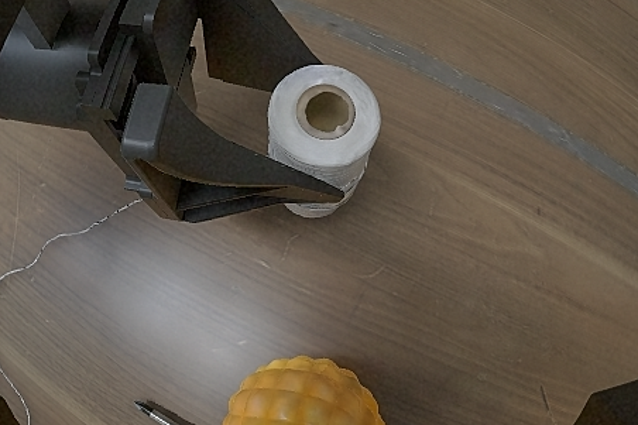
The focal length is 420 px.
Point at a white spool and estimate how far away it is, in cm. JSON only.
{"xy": [326, 116], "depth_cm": 20.4}
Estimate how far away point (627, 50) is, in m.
0.326
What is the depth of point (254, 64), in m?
0.194
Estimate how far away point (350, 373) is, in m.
0.217
